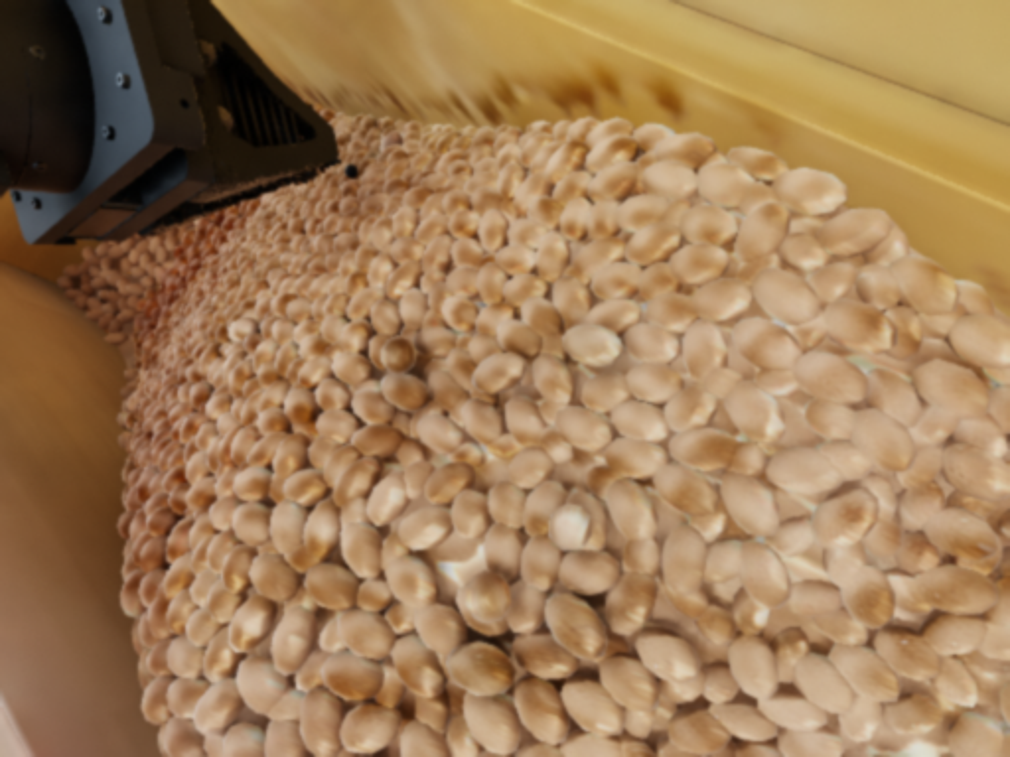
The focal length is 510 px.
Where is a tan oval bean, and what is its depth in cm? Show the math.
Location: (582, 340)
Edges: (564, 345), (622, 345)
Span in pixels = 622 − 564 = 58 px
True span ≈ 1.6 cm
Distance = focal length × true span / span in pixels = 510 × 1.6 / 58 = 14.1 cm
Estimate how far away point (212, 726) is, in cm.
13.8
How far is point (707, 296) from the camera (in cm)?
13.2
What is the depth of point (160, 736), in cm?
14.8
